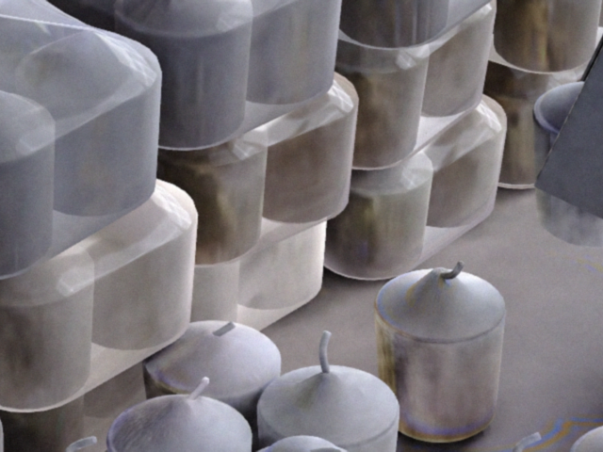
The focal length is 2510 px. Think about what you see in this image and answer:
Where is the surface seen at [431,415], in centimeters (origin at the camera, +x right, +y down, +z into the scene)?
(3.7, 5.5, 72.5)

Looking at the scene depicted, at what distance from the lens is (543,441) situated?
73.5cm

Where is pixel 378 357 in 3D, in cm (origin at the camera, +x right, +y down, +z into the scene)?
(2.2, 3.8, 73.1)

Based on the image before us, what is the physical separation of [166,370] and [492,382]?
0.099m

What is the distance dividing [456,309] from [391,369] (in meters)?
0.026

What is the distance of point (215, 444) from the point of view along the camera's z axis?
2.173 ft

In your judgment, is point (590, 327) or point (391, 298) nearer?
point (391, 298)

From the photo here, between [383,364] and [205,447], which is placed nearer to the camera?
[205,447]

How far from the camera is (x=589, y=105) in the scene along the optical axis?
0.690 metres

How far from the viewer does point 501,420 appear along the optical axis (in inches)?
29.28

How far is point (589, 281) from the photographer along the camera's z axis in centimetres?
80.9

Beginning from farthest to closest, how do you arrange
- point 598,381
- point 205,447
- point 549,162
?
1. point 598,381
2. point 549,162
3. point 205,447

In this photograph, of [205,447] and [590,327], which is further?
[590,327]

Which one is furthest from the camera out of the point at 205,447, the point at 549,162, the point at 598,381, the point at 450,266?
the point at 450,266

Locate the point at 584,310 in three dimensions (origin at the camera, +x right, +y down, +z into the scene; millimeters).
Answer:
(89, 27, 794)

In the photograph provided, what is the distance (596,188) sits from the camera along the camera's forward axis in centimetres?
70.4

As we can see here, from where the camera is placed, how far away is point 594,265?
0.817m

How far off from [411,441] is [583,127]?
0.357 feet

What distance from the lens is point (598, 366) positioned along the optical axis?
30.22 inches

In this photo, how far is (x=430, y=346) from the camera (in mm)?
711

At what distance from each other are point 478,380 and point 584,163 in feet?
0.234

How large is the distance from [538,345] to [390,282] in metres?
0.067

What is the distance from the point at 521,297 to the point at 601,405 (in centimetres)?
6.2
